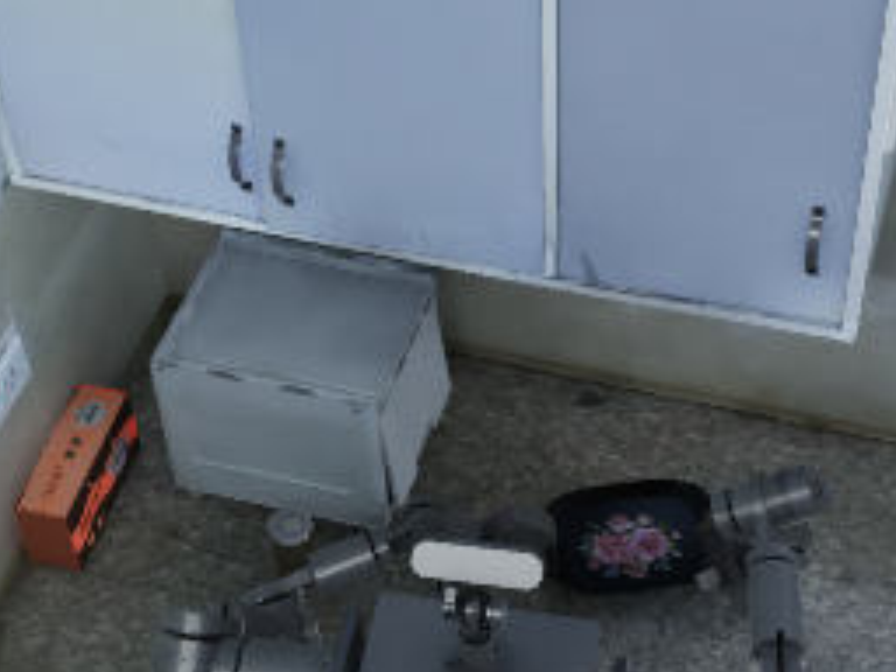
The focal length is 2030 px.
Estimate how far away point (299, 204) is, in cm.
277.2
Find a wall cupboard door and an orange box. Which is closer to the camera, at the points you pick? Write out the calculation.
Wall cupboard door: pixel (722, 201), depth ≈ 257.3 cm
Orange box: pixel (78, 512), depth ≈ 313.1 cm
Comparison: 257.3 < 313.1
Closer: wall cupboard door
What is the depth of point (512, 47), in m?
2.479
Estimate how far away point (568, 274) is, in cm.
273.9
